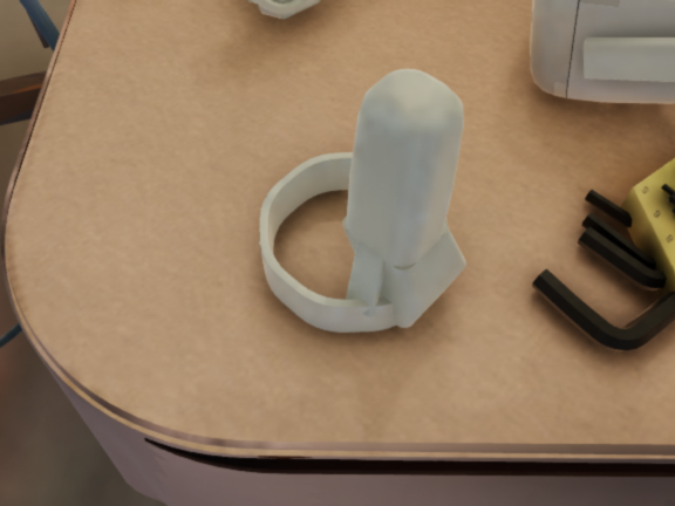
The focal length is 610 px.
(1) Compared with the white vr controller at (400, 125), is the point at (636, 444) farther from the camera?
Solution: yep
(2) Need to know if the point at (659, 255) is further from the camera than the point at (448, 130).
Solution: yep
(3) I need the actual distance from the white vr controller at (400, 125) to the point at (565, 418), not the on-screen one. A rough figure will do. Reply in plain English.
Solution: Straight line: 6 inches.
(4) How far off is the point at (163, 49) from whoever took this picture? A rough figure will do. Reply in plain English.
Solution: Its depth is about 16 inches.
